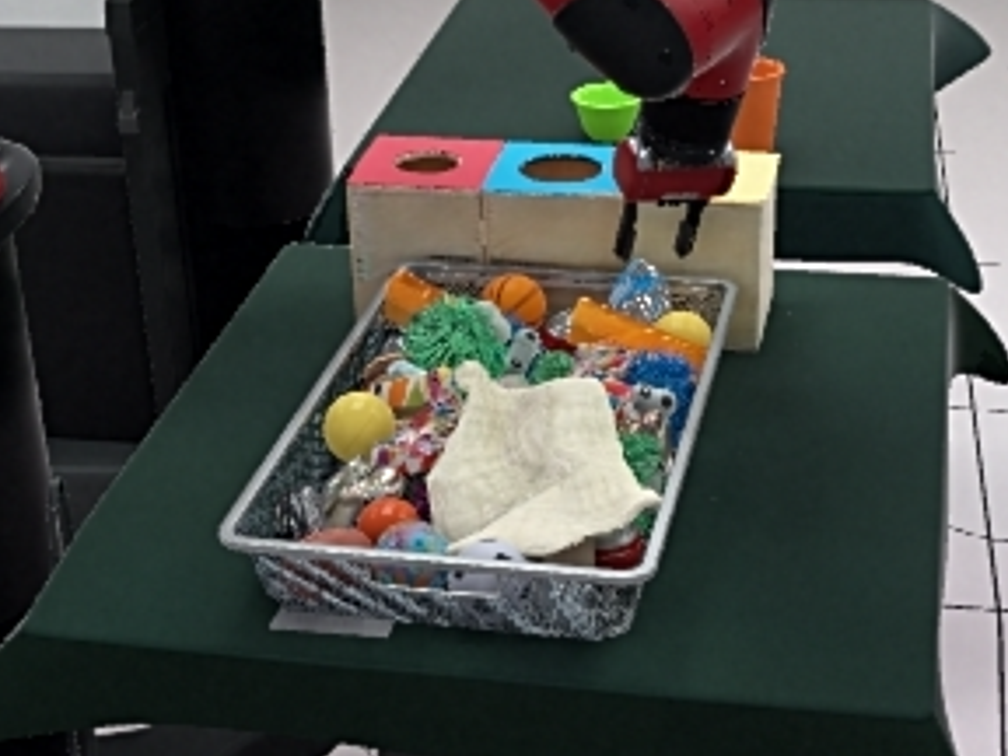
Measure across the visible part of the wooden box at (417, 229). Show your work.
True size ≈ 12.8 cm
Edges: (350, 229), (482, 229)
Size in pixels = 482 - 350 = 132 px
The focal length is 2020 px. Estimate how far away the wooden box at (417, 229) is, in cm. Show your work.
Distance = focal length × true size / size in pixels = 2020 × 12.8 / 132 = 195.9 cm
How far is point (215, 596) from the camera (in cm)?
154.7
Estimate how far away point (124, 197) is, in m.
2.737
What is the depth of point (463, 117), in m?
2.505
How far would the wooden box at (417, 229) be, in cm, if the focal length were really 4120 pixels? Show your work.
Distance = focal length × true size / size in pixels = 4120 × 12.8 / 132 = 399.5 cm
